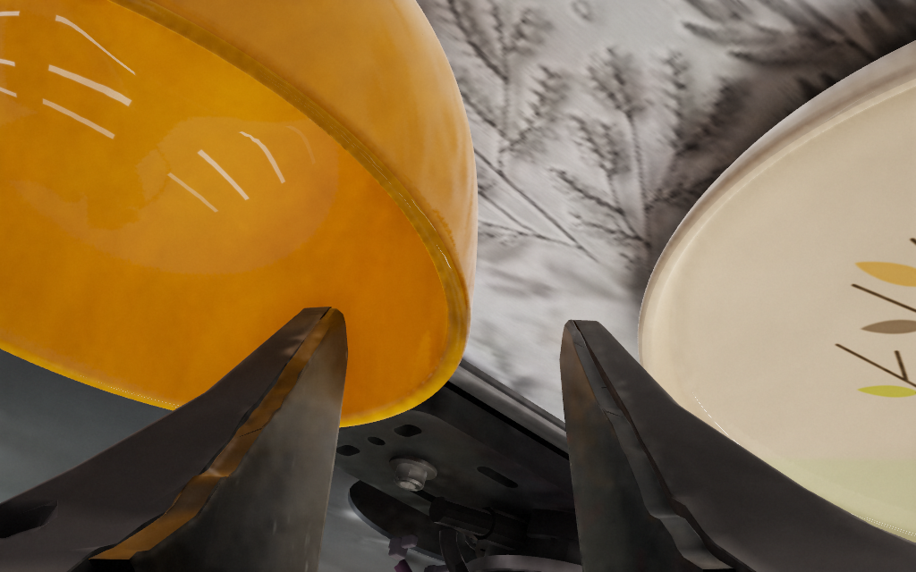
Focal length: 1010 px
Still short of the spot at pixel (892,70) after the jaws advance 13 mm straight ahead?
Yes
Under 100 mm from my fingertips to the spot at pixel (638,6)?
Yes
Which direction, left or right, aligns the end effector with the spot at pixel (603,252)?
I'm going with right.
Sideways, where's the spot at pixel (892,70) compared to the fingertips?
61 mm right.
Along the approach axis only, how far from the fingertips to the spot at pixel (603,252)?
Around 49 mm to go.
